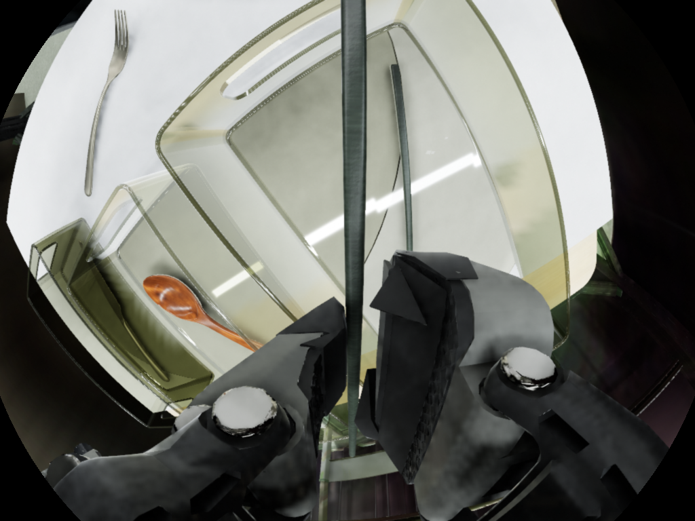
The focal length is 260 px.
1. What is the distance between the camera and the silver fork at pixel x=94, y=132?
133 mm
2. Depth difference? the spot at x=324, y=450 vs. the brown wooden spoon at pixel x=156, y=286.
1035 mm
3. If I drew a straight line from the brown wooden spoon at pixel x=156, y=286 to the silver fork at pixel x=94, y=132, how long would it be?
167 mm
